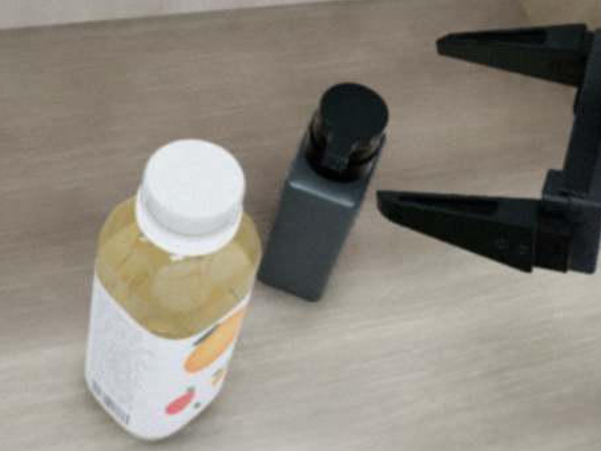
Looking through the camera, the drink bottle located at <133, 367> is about 19.3in away.
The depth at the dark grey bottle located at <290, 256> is 22.9in.
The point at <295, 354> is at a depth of 23.4in.
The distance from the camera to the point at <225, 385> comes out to 22.7in.
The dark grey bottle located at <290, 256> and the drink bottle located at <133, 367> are 4.8in apart.
